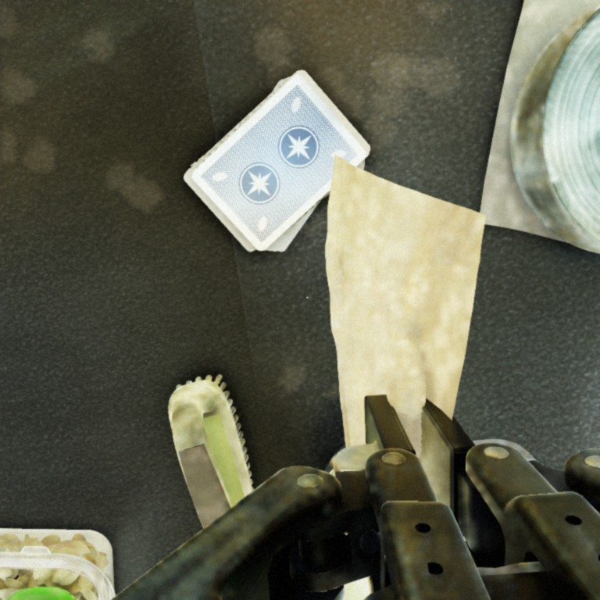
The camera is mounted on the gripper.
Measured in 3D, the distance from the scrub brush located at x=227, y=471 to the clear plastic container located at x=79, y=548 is 111mm.
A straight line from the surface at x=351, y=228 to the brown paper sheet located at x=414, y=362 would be 99mm long.
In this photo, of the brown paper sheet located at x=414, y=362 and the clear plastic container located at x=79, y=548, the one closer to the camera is the brown paper sheet.
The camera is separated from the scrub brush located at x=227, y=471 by 368mm.
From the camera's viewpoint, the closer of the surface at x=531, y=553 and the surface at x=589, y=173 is the surface at x=531, y=553.
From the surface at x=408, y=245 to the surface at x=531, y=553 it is 94mm.
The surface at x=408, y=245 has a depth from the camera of 169mm.
